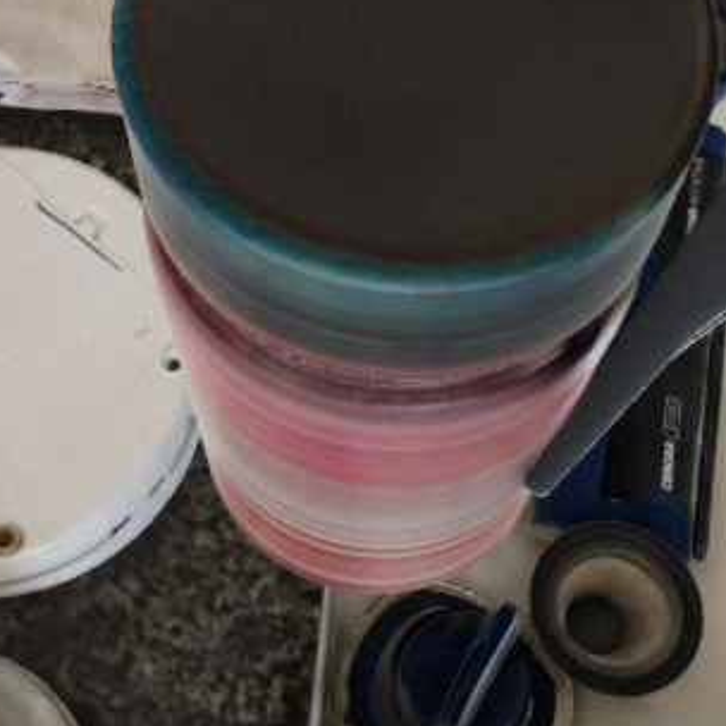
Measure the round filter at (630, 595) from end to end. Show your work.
Actual size ≈ 7.0 cm
Edges: (559, 667), (674, 552)
Size in pixels = √((674 - 559)² + (667 - 552)²) = 163 px
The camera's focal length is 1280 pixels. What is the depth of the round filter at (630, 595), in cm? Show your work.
Depth = focal length · actual size / size in pixels = 1280 · 7.0 / 163 = 55.0 cm
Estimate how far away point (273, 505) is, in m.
0.203
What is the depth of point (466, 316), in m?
0.125
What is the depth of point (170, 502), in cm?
46.0
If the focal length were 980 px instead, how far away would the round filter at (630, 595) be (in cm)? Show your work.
Depth = focal length · actual size / size in pixels = 980 · 7.0 / 163 = 42.1 cm
